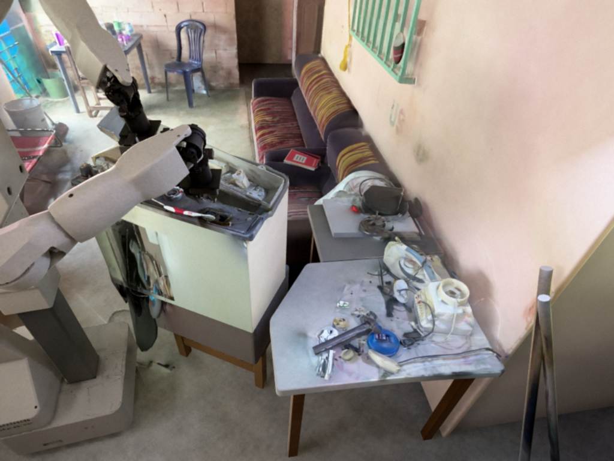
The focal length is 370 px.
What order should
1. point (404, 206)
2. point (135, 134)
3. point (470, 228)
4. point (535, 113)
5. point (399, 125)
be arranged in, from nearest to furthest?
point (135, 134), point (535, 113), point (470, 228), point (404, 206), point (399, 125)

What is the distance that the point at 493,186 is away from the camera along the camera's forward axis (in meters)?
1.380

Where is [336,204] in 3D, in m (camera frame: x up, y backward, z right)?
(0.133, -1.929, 0.155)

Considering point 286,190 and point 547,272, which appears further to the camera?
point 286,190

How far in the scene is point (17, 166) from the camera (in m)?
1.129

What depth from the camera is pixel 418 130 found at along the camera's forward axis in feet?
6.367

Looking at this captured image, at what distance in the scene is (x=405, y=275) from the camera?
155.3cm

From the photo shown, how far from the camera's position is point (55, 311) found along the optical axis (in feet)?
4.656

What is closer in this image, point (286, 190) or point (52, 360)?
point (286, 190)

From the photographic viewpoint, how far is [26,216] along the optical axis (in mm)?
1261

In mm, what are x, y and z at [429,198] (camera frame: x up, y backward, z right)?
(162, -1870, 616)

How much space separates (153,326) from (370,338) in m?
1.058

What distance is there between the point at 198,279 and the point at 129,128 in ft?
1.889

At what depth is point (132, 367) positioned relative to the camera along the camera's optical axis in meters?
1.909

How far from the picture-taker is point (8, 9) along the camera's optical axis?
1030mm

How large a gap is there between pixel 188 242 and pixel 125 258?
42.1cm

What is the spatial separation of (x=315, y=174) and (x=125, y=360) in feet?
5.469
